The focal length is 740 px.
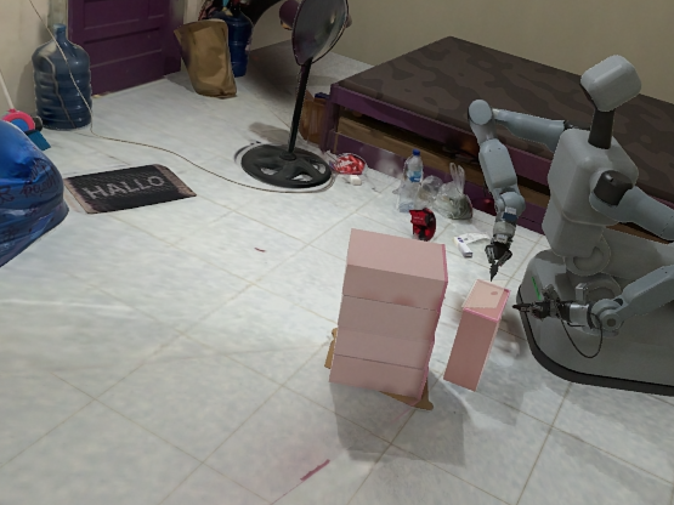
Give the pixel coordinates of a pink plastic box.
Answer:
(468, 346)

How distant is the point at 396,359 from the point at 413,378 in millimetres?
87

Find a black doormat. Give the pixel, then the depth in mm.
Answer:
[109, 192], 3206 mm

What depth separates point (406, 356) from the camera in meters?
2.320

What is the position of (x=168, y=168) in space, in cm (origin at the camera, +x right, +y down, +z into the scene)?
(-78.8, -39.5, 348.7)

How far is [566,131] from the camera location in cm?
244.8

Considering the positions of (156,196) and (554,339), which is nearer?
(554,339)

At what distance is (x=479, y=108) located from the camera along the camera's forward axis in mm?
2617

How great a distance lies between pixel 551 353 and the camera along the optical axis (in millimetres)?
2507

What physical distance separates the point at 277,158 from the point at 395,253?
5.127 feet

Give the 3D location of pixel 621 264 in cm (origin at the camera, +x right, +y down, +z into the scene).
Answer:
(96.5, 4.0, 248.7)

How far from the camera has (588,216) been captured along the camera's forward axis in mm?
2324

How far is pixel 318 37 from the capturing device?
10.618ft

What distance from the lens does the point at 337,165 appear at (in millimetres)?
3748

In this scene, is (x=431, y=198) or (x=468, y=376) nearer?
(x=468, y=376)

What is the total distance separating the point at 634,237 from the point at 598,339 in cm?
41.7

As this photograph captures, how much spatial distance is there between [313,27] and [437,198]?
97.9 centimetres

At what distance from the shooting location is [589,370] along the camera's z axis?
8.103 ft
